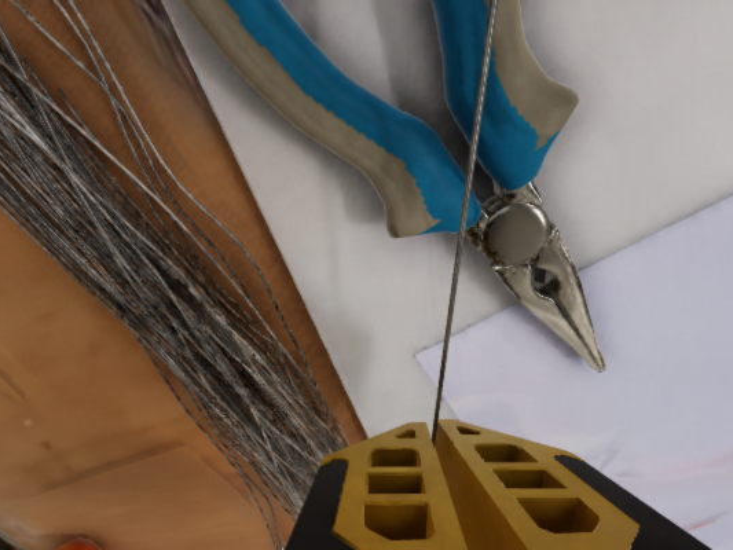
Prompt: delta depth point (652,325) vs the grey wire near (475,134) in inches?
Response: 2.2

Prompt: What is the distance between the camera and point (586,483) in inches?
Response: 2.7

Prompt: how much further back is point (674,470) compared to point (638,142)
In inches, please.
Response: 2.4

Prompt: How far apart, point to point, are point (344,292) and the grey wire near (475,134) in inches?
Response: 2.5

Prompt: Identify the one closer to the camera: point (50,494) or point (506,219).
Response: point (506,219)

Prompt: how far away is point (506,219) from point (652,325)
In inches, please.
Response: 2.8

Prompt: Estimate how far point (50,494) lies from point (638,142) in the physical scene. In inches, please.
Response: 10.6

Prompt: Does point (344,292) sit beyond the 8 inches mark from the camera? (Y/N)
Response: N

